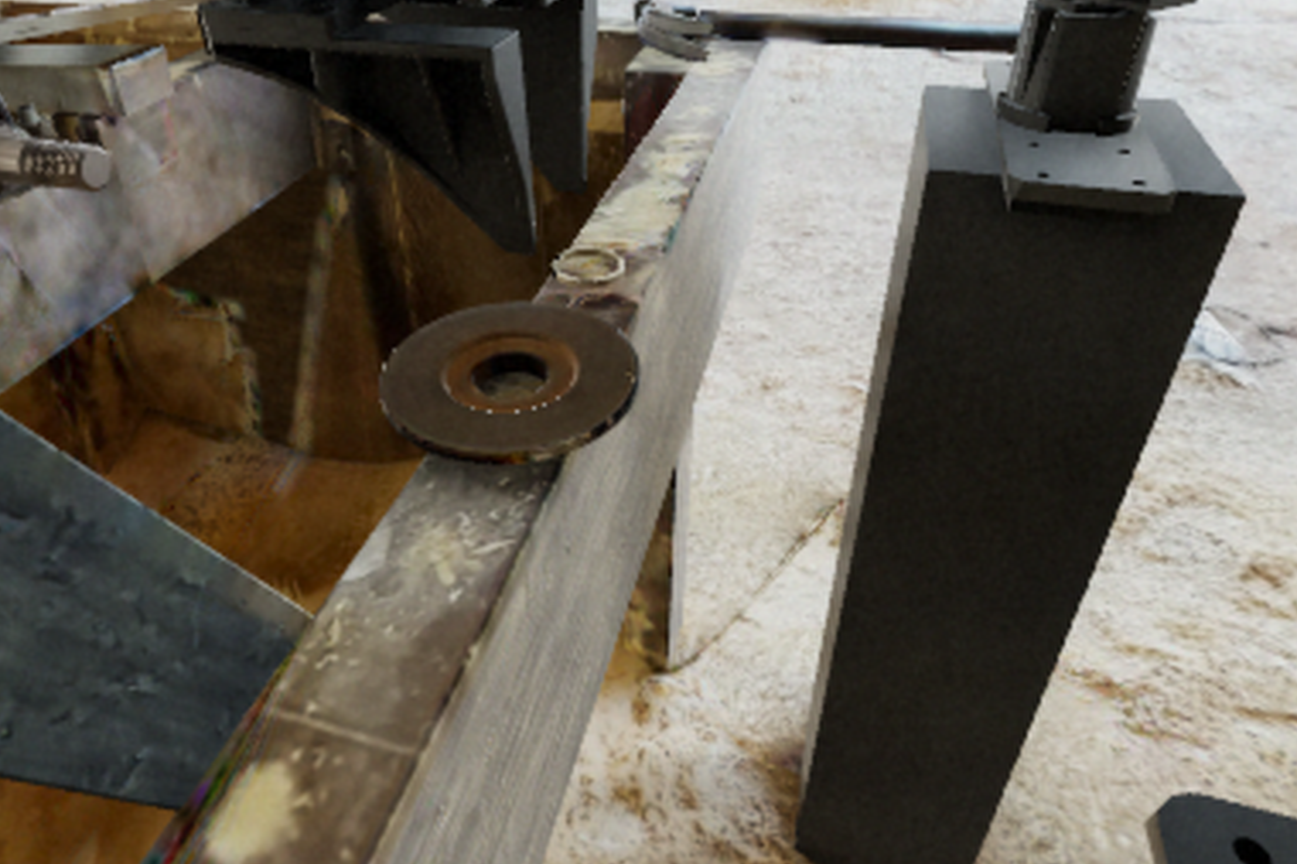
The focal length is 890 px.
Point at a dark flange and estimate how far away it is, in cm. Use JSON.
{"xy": [534, 343], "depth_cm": 31.1}
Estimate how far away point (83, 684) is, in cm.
15.6
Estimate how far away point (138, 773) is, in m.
0.172
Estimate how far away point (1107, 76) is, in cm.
44.4
